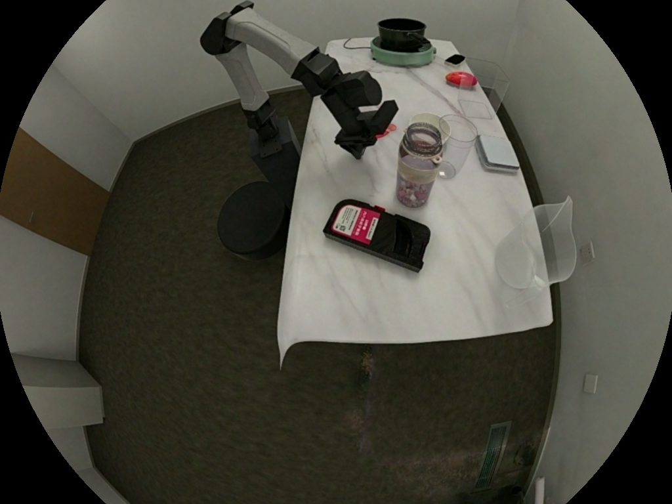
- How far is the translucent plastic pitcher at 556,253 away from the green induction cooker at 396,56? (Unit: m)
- Approx. 0.850 m
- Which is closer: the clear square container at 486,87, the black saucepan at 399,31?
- The clear square container
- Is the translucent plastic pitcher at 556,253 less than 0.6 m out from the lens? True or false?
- True
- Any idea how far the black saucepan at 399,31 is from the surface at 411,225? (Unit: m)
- Approx. 0.780 m
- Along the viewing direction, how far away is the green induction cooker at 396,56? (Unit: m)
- Approx. 0.662 m
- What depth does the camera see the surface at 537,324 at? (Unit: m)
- Approx. 0.376 m
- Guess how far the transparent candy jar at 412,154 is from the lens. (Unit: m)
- Approx. 0.353 m
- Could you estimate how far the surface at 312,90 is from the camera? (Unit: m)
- Approx. 0.375 m
